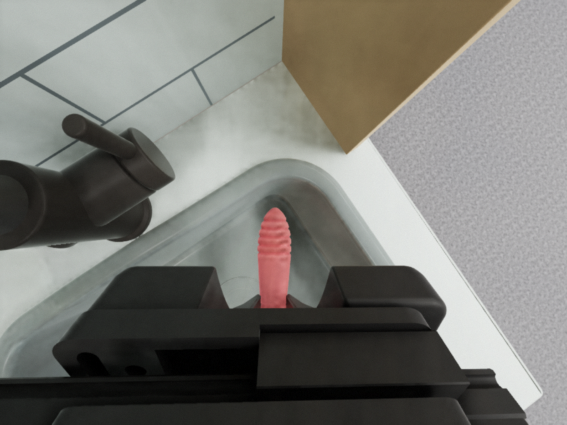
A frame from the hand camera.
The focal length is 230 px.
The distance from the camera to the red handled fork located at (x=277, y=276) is 5.7 inches.
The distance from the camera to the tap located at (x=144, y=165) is 3.9 inches.
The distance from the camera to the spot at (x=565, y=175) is 32.7 inches.
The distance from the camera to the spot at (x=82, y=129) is 2.8 inches.
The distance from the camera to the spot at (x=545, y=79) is 33.1 inches.
